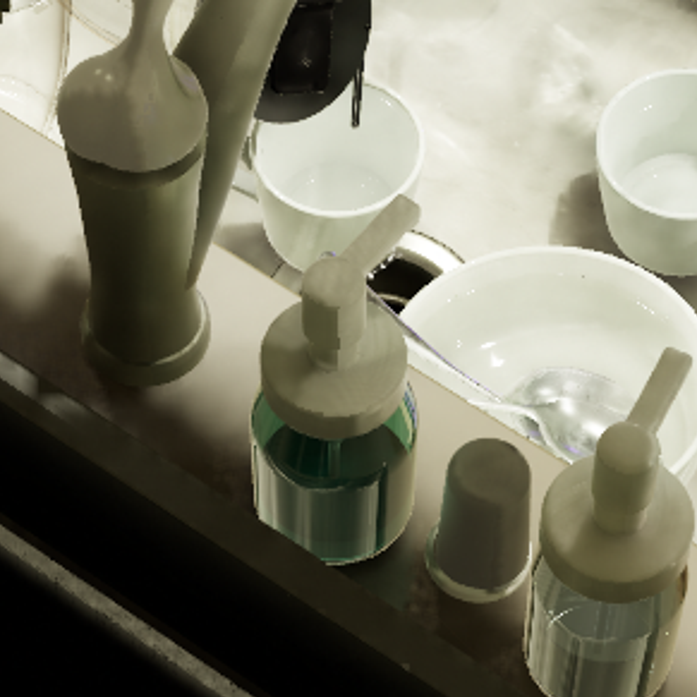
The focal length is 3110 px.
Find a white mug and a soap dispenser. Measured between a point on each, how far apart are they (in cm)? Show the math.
White mug: at (671, 161), depth: about 158.5 cm
Soap dispenser: at (628, 645), depth: about 121.4 cm
Gap across the image: about 24.5 cm
Depth gap = 158.5 - 121.4 = 37.1 cm
Straight-line distance = sqrt(gap across the image^2 + depth gap^2) = sqrt(24.5^2 + 37.1^2) = 44.5 cm
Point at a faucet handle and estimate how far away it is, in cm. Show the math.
Pixel: (144, 113)
Opposite edges: (55, 114), (191, 70)
Size in pixels = sqrt((191 - 55)^2 + (114 - 70)^2) = 143 px
Real size: about 5.8 cm
Depth = focal length * real size / size in pixels = 3110 * 5.8 / 143 = 126.1 cm
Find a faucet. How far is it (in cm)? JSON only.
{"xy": [130, 317], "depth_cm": 132.1}
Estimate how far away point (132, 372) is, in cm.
134.6
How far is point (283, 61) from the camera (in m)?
1.53
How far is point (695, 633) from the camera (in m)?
1.29
